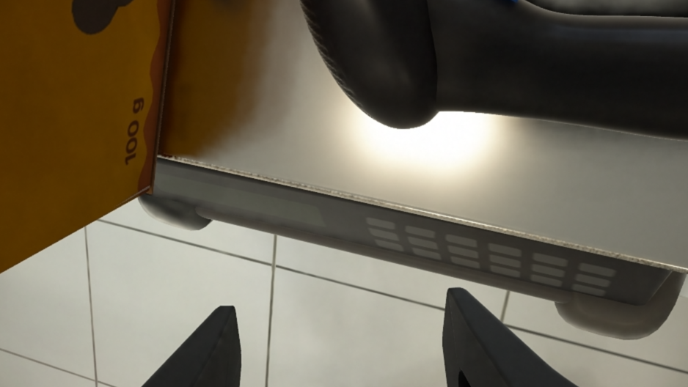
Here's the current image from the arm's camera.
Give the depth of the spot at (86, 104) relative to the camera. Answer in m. 0.245 m.
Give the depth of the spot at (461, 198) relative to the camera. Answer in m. 0.265 m.
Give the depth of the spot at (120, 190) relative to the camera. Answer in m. 0.291 m.
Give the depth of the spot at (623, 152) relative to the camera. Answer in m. 0.237 m.
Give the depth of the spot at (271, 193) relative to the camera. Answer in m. 0.342 m.
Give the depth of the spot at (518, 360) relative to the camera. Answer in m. 0.080 m.
